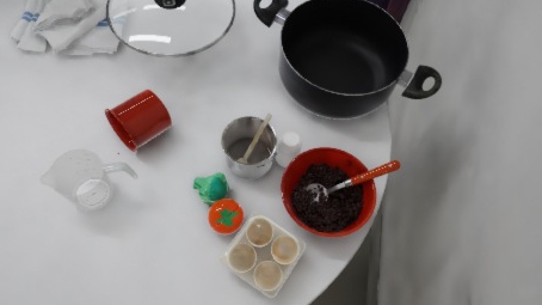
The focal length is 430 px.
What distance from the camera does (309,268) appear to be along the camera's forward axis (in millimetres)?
709

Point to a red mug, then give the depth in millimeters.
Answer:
(137, 116), 733 millimeters

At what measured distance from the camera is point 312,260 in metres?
0.716

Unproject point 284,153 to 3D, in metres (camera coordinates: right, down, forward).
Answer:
(0.024, 0.002, 0.753)

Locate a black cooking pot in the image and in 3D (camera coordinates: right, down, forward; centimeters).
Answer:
(346,42), at (16.5, -23.9, 93.5)

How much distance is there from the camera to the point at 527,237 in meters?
0.617

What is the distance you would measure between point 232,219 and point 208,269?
91 millimetres

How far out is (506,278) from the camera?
649 mm

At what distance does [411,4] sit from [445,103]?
709mm

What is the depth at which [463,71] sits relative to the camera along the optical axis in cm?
97.3

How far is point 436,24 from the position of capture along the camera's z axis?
1246 mm

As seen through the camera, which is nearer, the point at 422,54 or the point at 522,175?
the point at 522,175

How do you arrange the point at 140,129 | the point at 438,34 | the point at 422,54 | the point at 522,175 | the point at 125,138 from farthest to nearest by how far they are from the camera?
the point at 422,54 → the point at 438,34 → the point at 125,138 → the point at 140,129 → the point at 522,175

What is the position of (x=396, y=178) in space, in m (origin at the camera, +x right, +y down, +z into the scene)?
(0.402, 0.084, 1.361)

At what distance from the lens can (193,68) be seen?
0.885 metres

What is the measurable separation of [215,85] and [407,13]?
106.6 cm

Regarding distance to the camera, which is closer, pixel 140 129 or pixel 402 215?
pixel 140 129

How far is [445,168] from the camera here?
3.192 feet

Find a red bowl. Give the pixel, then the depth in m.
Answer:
(351, 169), 0.758 m

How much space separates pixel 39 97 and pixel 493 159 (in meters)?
0.849
